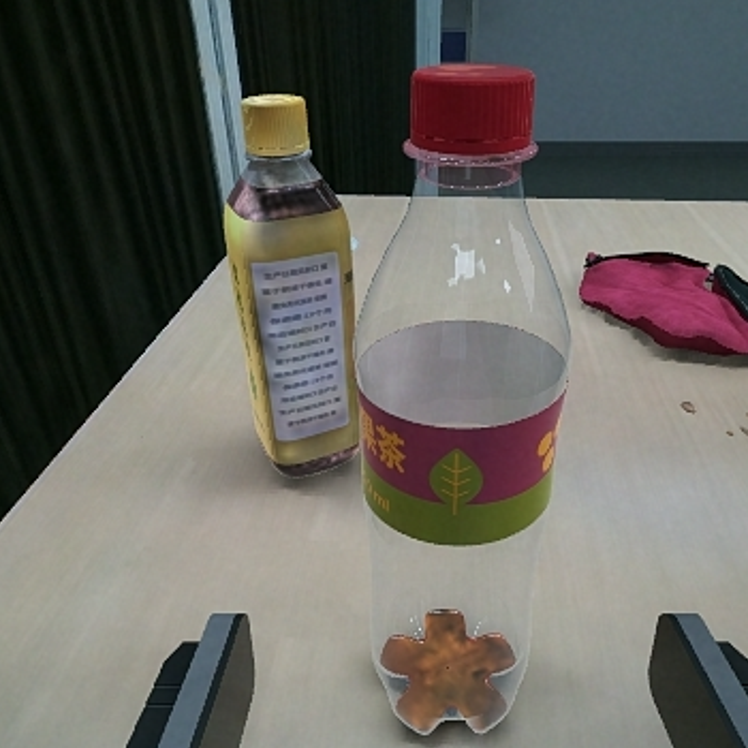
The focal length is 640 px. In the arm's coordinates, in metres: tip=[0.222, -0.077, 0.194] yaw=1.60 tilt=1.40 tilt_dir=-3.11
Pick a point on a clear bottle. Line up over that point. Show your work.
Clear bottle: at (434, 501)
Where the gripper would land: below the image
Gap right in the image ≈ -0.002 m
Gap up in the image ≈ 0.044 m
Image right, in the arm's axes = (cos(yaw), sin(yaw)) = (cos(1.60), sin(1.60)) = (-0.029, 1.000)
Image up, in the arm's axes = (-sin(yaw), cos(yaw)) = (-1.000, -0.029)
Move = gap right × image right + gap up × image up = -0.002 × (-0.029, 1.000) + 0.044 × (-1.000, -0.029) = (-0.044, -0.003) m
New position = tip + move = (0.222, -0.077) + (-0.044, -0.003) = (0.178, -0.080) m
Length of the move = √((-0.044)² + (-0.003)²) = 0.044 m
Lined up before moving (within 0.02 m)? 0.044 ≥ 0.02, so no
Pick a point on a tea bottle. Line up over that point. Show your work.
Tea bottle: at (304, 417)
Where the gripper would land: below the image
Gap right in the image ≈ -0.068 m
Gap up in the image ≈ 0.200 m
Image right, in the arm's axes = (cos(yaw), sin(yaw)) = (cos(1.60), sin(1.60)) = (-0.029, 1.000)
Image up, in the arm's axes = (-sin(yaw), cos(yaw)) = (-1.000, -0.029)
Move = gap right × image right + gap up × image up = -0.068 × (-0.029, 1.000) + 0.200 × (-1.000, -0.029) = (-0.198, -0.074) m
New position = tip + move = (0.222, -0.077) + (-0.198, -0.074) = (0.024, -0.151) m
Length of the move = √((-0.198)² + (-0.074)²) = 0.211 m
Lined up before moving (within 0.02 m)? 0.211 ≥ 0.02, so no
